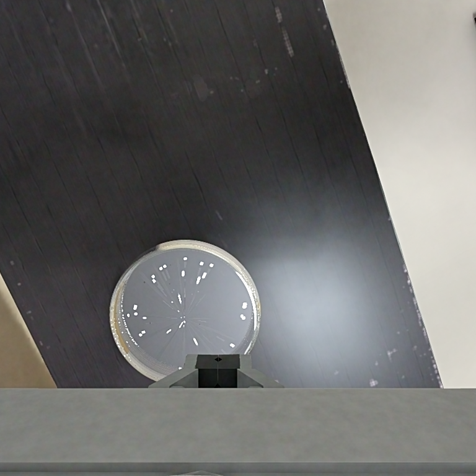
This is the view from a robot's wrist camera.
Seen from the wrist camera, the surface at <284, 104> sits off the gripper axis vertically, at 13 centimeters up.
Horizontally, the petri dish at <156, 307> is offset from the gripper to the left.
From the end effector fingertips to the surface at <113, 346> it is 12 centimeters.
Ignoring sideways offset, the petri dish is ahead of the fingertips along the approach axis by 6 centimeters.
Compared with the fingertips, the surface at <284, 104> sits off to the side by 4 centimeters right.
The distance from the camera to the surface at <284, 104> is 25 centimeters.
